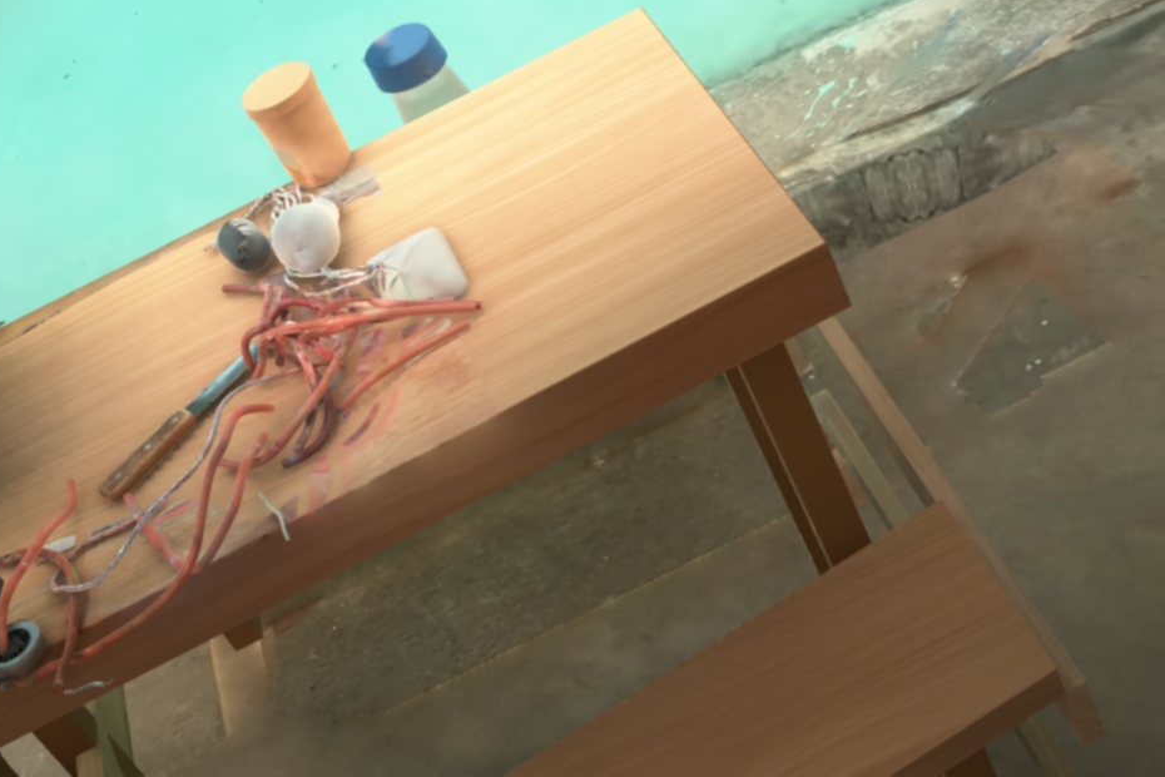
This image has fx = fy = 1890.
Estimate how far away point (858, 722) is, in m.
1.485
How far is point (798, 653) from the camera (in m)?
1.561
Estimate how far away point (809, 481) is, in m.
1.628
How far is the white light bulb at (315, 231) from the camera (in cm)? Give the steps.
Physical size ≈ 5.8 cm
Edges: (272, 231), (339, 231)
Size in the image = 339 - 272 = 67 px
Depth = focal length · physical size / size in the image = 1890 · 5.8 / 67 = 163.6 cm
